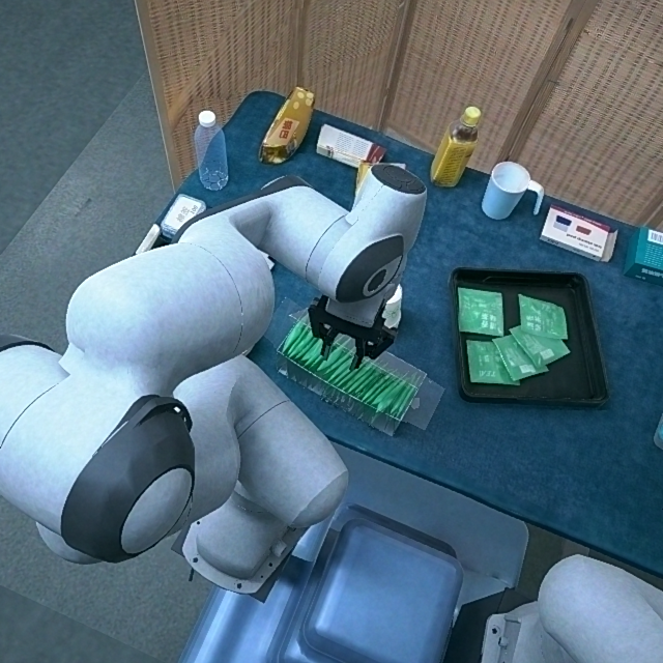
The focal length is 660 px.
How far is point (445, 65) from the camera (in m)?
2.017
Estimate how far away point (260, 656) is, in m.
1.312
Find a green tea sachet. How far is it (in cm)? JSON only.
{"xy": [544, 348], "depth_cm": 125.7}
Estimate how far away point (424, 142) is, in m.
2.307
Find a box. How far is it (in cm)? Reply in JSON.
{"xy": [285, 323], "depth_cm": 114.5}
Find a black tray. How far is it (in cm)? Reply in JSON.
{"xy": [581, 374], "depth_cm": 125.2}
